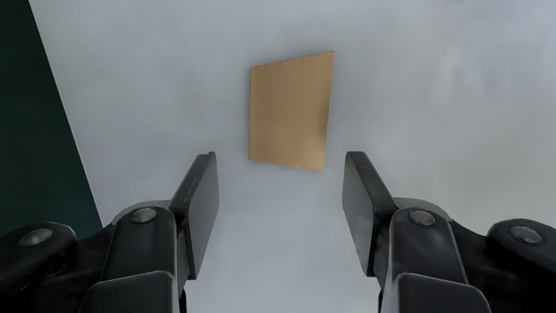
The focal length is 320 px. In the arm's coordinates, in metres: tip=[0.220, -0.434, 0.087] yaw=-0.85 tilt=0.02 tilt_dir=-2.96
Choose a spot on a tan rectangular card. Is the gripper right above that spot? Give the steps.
Tan rectangular card: at (283, 84)
Where the gripper would land: (280, 149)
Error right in the image ≈ 0.001 m
Error up in the image ≈ 0.027 m
Image right, in the arm's axes = (cos(yaw), sin(yaw)) = (cos(-0.85), sin(-0.85)) = (0.660, -0.751)
Image up, in the arm's axes = (-sin(yaw), cos(yaw)) = (0.751, 0.660)
Move = error right × image right + error up × image up = 0.001 × (0.660, -0.751) + 0.027 × (0.751, 0.660) = (0.021, 0.017) m
New position = tip + move = (0.220, -0.434) + (0.021, 0.017) = (0.241, -0.417) m
Length of the move = √(0.021² + 0.017²) = 0.027 m
Lined up (within 0.02 m)? 0.027 ≥ 0.02, so no
